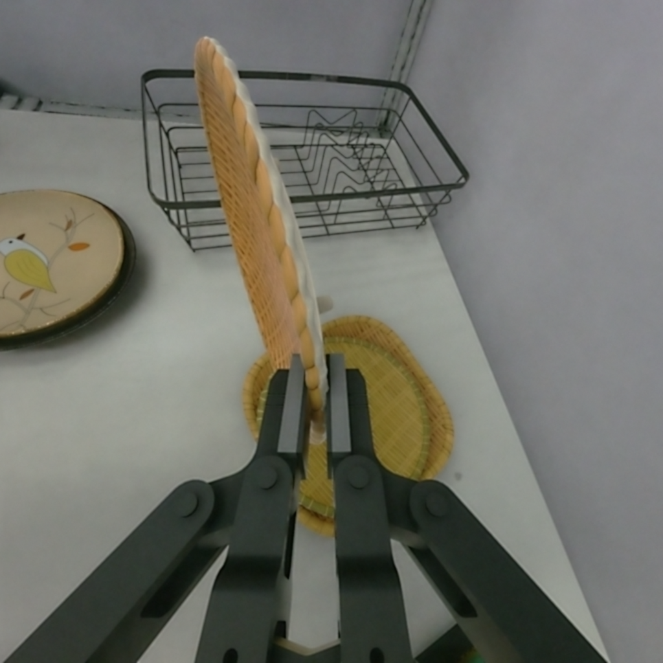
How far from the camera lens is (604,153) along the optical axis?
27.8cm

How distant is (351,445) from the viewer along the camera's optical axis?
0.281 feet

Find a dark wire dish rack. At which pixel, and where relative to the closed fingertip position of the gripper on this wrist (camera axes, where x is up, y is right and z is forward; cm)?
[356,195], offset (18.3, 3.5, 25.1)

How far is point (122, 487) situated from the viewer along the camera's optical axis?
285mm

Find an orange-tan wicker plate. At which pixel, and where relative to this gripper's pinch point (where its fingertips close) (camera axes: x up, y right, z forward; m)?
(250, 177), offset (0.098, -0.037, 0.045)

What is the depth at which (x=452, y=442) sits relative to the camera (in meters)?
0.319

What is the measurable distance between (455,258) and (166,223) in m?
0.450

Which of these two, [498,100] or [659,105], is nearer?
[659,105]

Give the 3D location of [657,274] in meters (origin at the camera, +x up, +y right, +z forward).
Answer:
(0.047, 0.270, 0.247)

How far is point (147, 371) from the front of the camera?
336 mm

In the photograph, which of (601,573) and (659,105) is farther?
(601,573)

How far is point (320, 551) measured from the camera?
0.289 metres

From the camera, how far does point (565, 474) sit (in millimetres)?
333

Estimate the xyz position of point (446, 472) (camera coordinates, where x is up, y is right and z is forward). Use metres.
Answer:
(-0.162, 0.133, 0.343)

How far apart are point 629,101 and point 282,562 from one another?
415 mm

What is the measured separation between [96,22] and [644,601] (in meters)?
1.024

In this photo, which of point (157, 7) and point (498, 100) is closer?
point (498, 100)

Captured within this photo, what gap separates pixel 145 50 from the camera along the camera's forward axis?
524 millimetres

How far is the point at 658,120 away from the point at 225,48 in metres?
0.644
